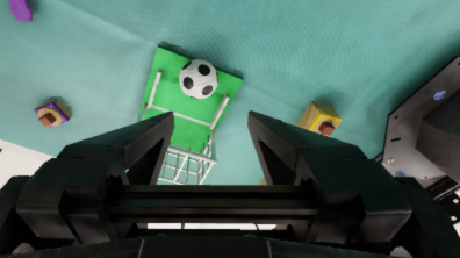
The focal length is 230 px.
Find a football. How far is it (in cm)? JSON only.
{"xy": [201, 78], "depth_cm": 23.7}
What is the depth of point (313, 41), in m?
0.263
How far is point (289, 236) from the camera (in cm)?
9.9
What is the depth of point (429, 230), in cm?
6.9
